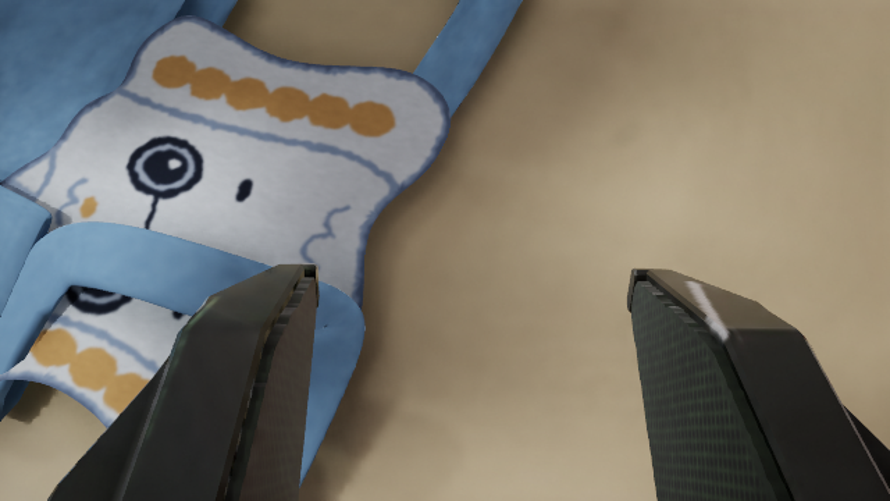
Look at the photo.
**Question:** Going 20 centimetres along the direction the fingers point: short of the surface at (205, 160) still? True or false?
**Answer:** false

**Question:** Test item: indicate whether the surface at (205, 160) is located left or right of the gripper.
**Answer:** Left, that's it.

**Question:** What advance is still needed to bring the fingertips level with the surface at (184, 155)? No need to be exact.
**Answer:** That'd be 10 centimetres.

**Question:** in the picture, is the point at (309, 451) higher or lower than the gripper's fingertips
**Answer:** The point at (309, 451) is lower in the picture.

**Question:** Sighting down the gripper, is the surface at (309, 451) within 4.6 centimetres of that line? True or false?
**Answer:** false

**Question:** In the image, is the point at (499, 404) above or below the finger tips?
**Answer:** The point at (499, 404) appears below the finger tips in the image.

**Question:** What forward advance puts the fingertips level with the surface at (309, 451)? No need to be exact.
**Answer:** Approximately 4 centimetres.

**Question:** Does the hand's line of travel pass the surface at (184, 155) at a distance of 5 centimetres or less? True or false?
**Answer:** false

